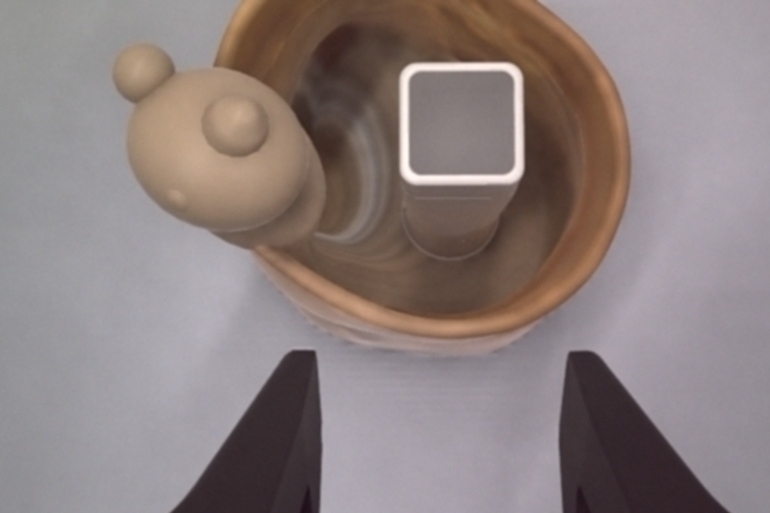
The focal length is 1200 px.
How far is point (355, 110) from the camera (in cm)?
27.9
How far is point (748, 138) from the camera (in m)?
0.283
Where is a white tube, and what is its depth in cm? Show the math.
Location: (462, 133)
Opposite edges: (399, 151), (524, 151)
Apparent span = 524 - 399 = 125 px
Physical span ≈ 2.0 cm
Distance from the camera = focal length · physical span / apparent span = 1200 · 2.0 / 125 = 19.2 cm
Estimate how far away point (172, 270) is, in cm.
28.3
